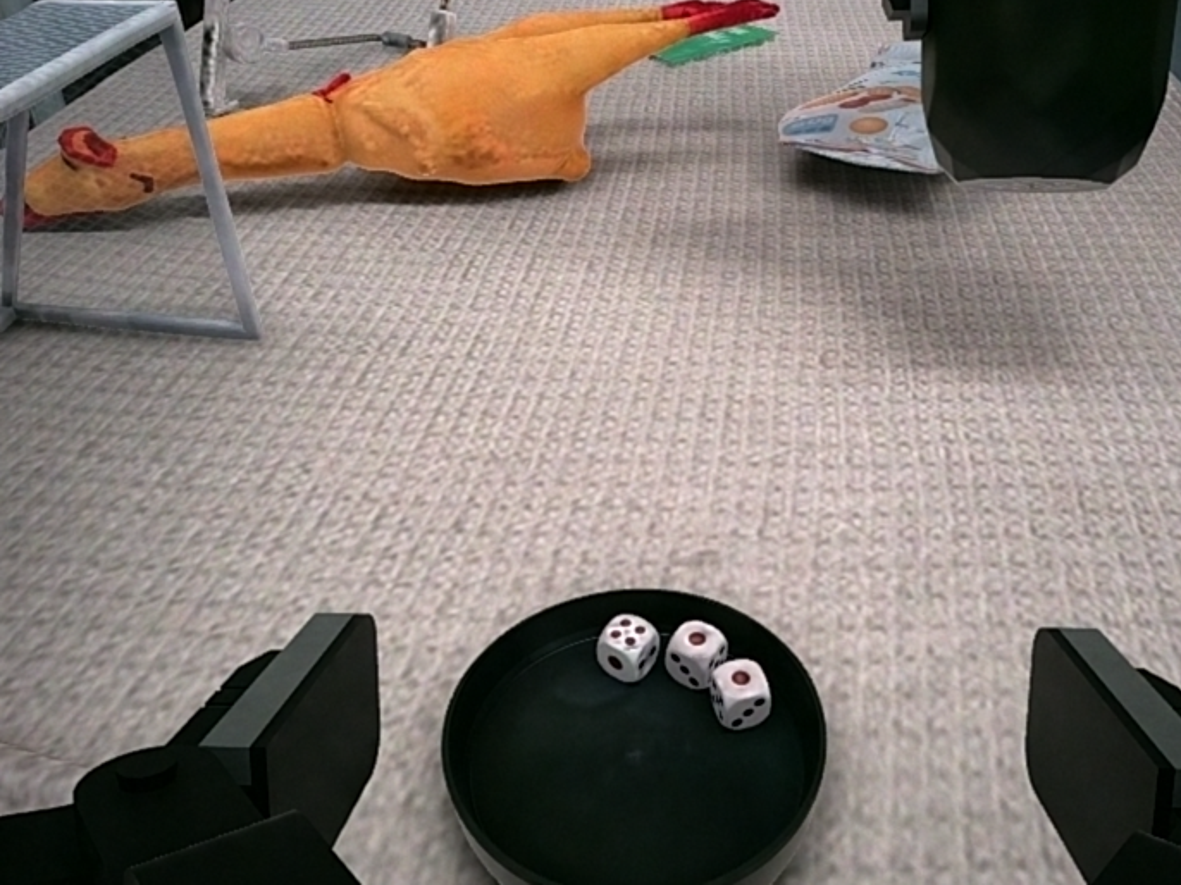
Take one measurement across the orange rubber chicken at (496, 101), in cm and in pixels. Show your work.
Actual size ≈ 7.0 cm
Endpoints: (490, 32), (504, 182)
Size in pixels = √((504 - 490)² + (182 - 32)²) = 151 px
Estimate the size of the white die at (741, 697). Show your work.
Actual size ≈ 1.5 cm
Endpoints: (732, 661), (748, 726)
Size in pixels = √((748 - 732)² + (726 - 661)²) = 67 px
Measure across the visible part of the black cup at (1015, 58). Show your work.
Actual size ≈ 7.2 cm
Endpoints: (921, 52), (1170, 69)
Size in pixels = √((1170 - 921)² + (69 - 52)²) = 250 px
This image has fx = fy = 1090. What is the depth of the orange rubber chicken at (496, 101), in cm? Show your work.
Distance from the camera = focal length · actual size / size in pixels = 1090 · 7.0 / 151 = 50.5 cm
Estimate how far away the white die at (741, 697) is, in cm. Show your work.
Distance from the camera = focal length · actual size / size in pixels = 1090 · 1.5 / 67 = 24.4 cm
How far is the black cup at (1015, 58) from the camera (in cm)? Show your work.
Distance from the camera = focal length · actual size / size in pixels = 1090 · 7.2 / 250 = 31.4 cm
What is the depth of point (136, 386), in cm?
37.2
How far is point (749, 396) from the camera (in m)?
0.368
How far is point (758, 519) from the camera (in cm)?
31.6
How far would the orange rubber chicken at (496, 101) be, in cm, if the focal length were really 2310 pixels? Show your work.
Distance from the camera = focal length · actual size / size in pixels = 2310 · 7.0 / 151 = 107.1 cm
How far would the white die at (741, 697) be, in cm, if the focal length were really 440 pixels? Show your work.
Distance from the camera = focal length · actual size / size in pixels = 440 · 1.5 / 67 = 9.9 cm
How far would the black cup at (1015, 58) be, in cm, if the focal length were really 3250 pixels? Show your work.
Distance from the camera = focal length · actual size / size in pixels = 3250 · 7.2 / 250 = 93.6 cm
